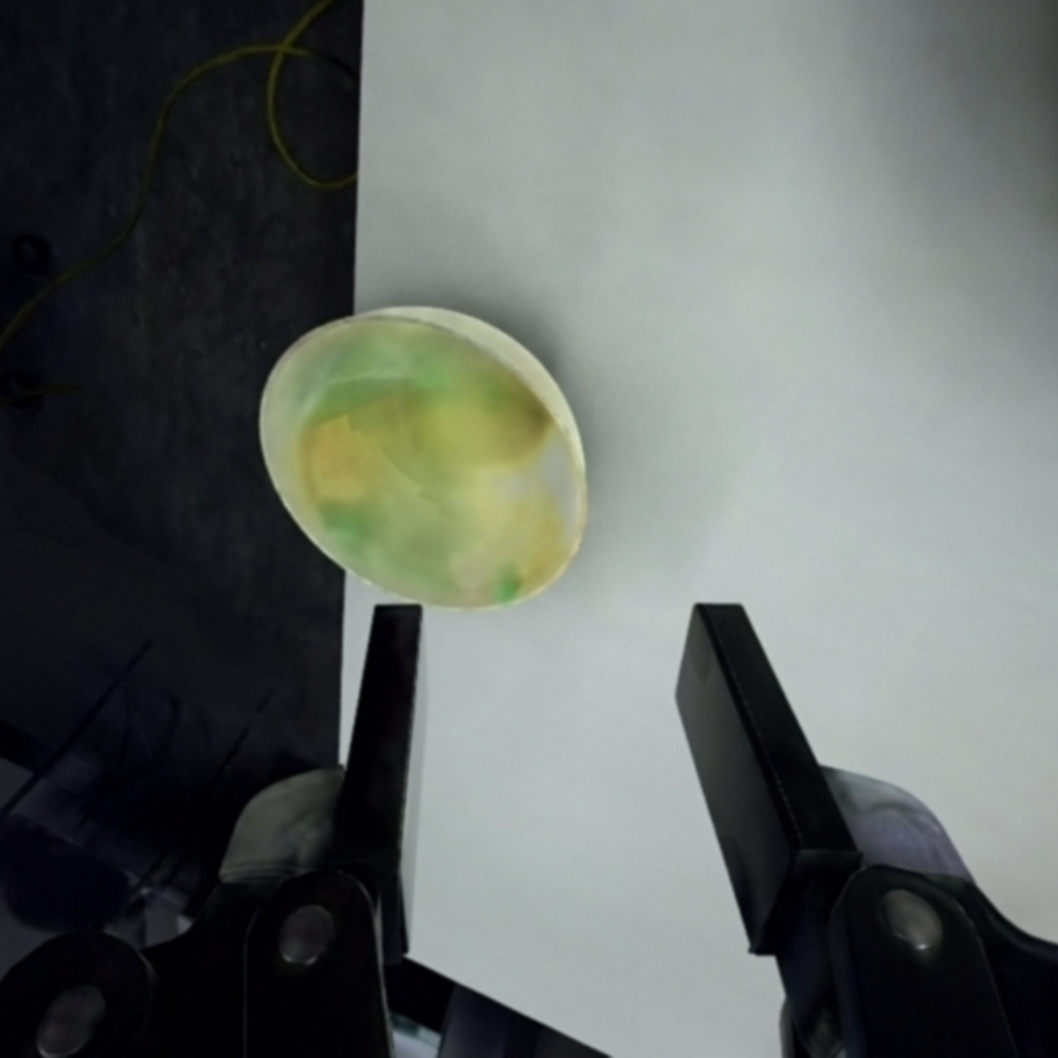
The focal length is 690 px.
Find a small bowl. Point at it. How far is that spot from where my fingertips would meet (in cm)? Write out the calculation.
Where the fingertips would meet: pixel (552, 639), depth ≈ 10.8 cm
Small bowl: pixel (418, 454), depth ≈ 20.1 cm
Forward = object depth − fingertip depth = 20.1 − 10.8 = 9.3 cm
Right of the fingertips ≈ -2.9 cm
Down from the fingertips ≈ -2.6 cm
Distance = √(forward² + right² + down²) = √(9.3² + (-2.9)² + (-2.6)²) = 10.1 cm
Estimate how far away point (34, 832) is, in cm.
147.0
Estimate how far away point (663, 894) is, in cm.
28.5
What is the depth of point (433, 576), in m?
0.19
